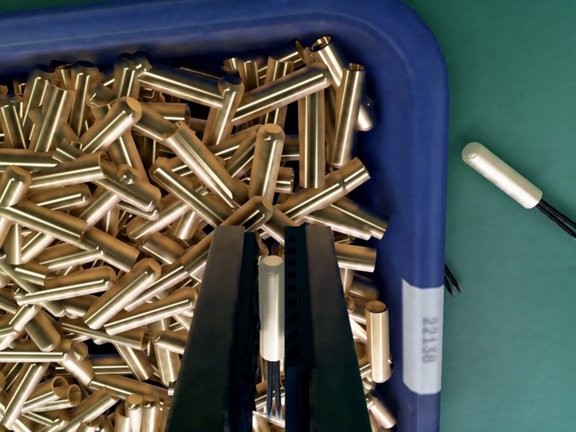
[request] Which lies at the greater depth: the white cylindrical component located at (x=501, y=168) or the spot at pixel (x=418, y=102)?
[reply] The white cylindrical component located at (x=501, y=168), it's more distant.
[request] What is the depth separation between the spot at pixel (x=212, y=164) and the spot at pixel (x=46, y=384), the farther of the two? Report lengths in centimeters.
[reply] The spot at pixel (x=46, y=384) is farther by 3 centimeters.
[request] Estimate depth: the spot at pixel (x=357, y=221). Report lengths in centimeters.
[reply] Around 15 centimeters.
[request] Can you tell how far the spot at pixel (x=18, y=264) is from the camera? Report lengths in centimeters.
[reply] The camera is 14 centimeters from the spot at pixel (x=18, y=264).
[request] Range to the spot at pixel (x=92, y=398)? Report lengths in centimeters.
[reply] Roughly 17 centimeters from the viewpoint.
[request] Depth reading at the spot at pixel (x=72, y=93)? Report lengths in centimeters.
[reply] About 13 centimeters from the camera.
